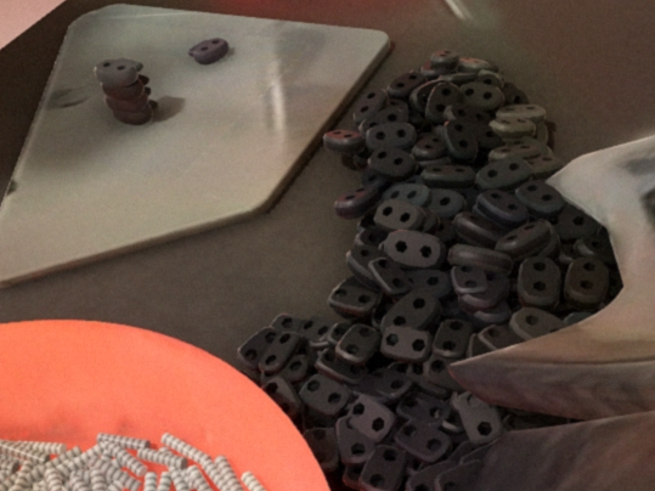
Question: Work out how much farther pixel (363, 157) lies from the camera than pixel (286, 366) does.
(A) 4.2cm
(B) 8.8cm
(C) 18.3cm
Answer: (B)

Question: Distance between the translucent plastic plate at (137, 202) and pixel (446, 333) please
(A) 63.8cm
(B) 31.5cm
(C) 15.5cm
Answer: (C)

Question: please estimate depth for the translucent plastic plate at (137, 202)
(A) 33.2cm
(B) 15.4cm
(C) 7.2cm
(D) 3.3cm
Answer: (A)

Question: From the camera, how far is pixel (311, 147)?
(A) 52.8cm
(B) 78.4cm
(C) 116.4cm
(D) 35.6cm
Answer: (D)

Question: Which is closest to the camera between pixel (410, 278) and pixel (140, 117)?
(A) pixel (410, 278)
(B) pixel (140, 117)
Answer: (A)

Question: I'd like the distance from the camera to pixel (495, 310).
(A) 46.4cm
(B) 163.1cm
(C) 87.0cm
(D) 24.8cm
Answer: (D)

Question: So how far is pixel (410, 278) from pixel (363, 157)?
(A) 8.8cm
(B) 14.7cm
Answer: (A)

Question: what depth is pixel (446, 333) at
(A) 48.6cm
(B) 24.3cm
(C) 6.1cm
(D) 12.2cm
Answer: (B)

